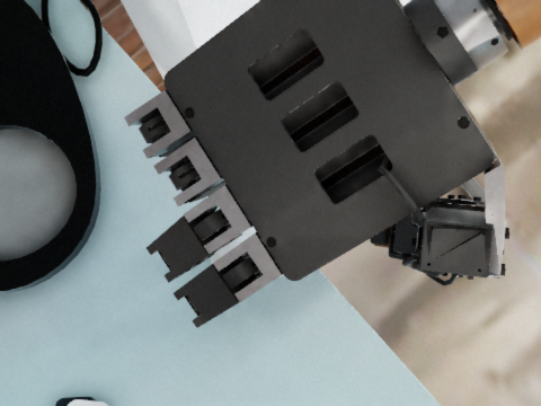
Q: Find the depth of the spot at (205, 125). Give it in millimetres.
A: approximately 361 mm
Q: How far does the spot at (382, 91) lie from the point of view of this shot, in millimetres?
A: approximately 333 mm
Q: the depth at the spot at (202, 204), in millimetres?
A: approximately 367 mm
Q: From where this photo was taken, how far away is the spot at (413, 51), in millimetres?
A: approximately 326 mm
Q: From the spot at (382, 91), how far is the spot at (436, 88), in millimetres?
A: approximately 25 mm
